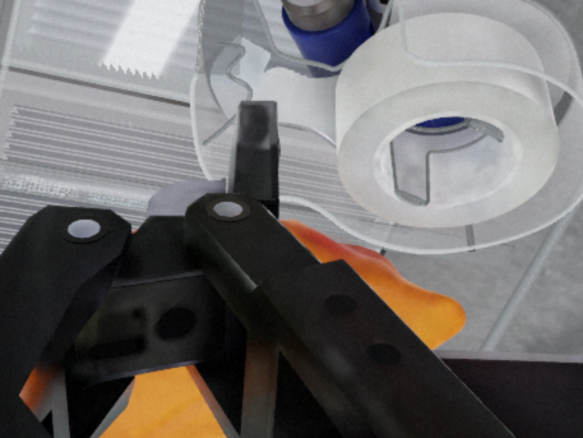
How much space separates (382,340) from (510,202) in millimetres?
106

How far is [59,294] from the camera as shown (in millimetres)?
104

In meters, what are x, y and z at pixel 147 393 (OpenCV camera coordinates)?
(-0.030, 0.037, 0.193)

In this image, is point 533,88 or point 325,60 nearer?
point 533,88

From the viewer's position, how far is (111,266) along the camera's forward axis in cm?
11.2

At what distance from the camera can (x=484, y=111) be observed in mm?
169

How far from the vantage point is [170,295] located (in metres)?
0.119

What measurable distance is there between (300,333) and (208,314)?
1.24 inches

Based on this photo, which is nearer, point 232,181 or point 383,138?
point 232,181

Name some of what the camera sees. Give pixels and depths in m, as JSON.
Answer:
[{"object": "small clear tape dispenser", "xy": [331, 124], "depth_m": 0.201}]

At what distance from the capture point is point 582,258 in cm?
29.2

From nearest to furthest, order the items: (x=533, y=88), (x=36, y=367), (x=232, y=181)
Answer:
(x=36, y=367) < (x=232, y=181) < (x=533, y=88)

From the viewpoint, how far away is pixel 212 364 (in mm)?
128

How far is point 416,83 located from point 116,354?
3.04 inches

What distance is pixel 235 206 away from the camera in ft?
0.398

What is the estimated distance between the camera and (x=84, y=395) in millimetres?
122

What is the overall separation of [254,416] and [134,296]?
22 mm

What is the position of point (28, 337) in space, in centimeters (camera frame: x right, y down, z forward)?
(-2.8, 1.3, 9.7)
